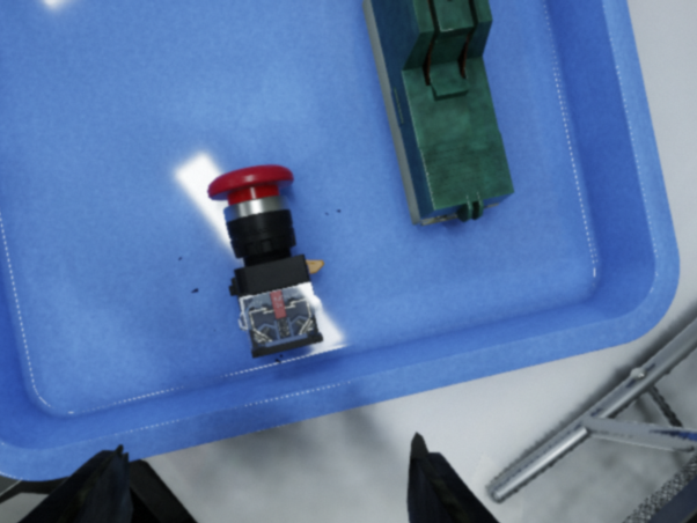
From the fingertips, the distance to point 639,402 comes to 22.4 centimetres.
The silver mesh rack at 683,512 lies roughly 15.3 centimetres from the fingertips.
The left/right displacement of point 220,27 relative to the tool tip is 3.6 centimetres to the left.
From the fingertips, the distance to point 690,256 comes to 25.9 centimetres.
Looking down the gripper's axis, the fingertips are behind point 220,27 by 15.4 centimetres.
In the tool frame, the up-or-down offset from the tool line to point 220,27 is 12.8 centimetres up.
